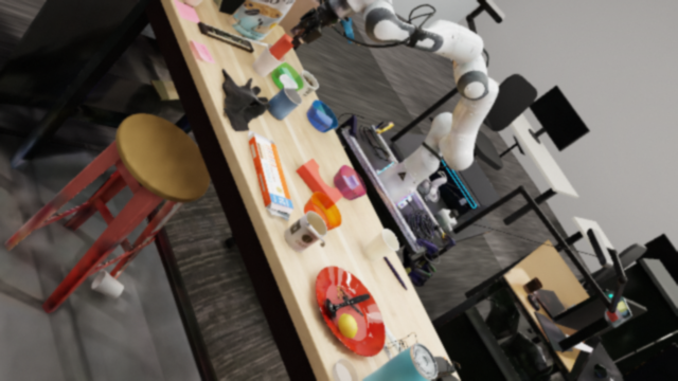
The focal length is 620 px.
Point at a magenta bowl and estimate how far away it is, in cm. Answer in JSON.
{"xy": [340, 184], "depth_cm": 196.9}
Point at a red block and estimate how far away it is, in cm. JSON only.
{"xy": [281, 46], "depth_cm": 199.0}
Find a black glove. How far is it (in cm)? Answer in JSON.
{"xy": [244, 115], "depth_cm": 180.7}
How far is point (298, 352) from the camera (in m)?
1.505
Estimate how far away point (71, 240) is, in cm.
240.7
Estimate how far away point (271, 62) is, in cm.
201.0
